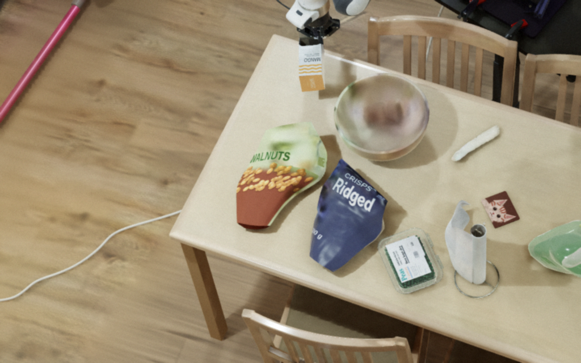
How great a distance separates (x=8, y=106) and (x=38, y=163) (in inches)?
9.38

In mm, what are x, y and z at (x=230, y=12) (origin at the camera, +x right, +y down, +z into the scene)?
(-224, -628, 6064)

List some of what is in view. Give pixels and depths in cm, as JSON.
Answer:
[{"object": "paper towel roll", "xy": [464, 250], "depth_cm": 444.1}, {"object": "clear plastic container", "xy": [411, 266], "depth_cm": 457.5}, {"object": "bowl", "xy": [374, 114], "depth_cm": 487.5}, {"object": "wooden chair", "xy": [483, 36], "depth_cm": 487.8}, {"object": "tea box", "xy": [308, 50], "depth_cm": 480.7}, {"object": "dark blue bag", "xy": [347, 223], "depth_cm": 464.0}]

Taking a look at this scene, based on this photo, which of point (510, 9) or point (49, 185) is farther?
point (49, 185)

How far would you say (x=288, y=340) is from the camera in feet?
14.897

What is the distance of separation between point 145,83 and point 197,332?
1025mm

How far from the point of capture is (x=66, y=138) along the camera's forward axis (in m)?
5.857

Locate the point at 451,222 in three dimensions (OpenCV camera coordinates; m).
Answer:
(0.439, 0.112, 4.465)

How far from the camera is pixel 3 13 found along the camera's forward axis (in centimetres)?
616.2

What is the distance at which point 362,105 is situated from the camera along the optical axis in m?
4.864

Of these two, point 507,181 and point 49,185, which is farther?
point 49,185

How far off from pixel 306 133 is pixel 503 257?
0.669 metres

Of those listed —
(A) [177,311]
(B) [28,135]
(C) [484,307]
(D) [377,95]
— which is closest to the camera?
(C) [484,307]

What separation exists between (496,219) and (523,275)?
0.193 meters

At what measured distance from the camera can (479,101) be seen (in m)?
4.883

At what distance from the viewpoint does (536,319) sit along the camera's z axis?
4514mm

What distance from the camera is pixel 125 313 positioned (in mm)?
5485

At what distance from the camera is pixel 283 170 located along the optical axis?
4713 mm
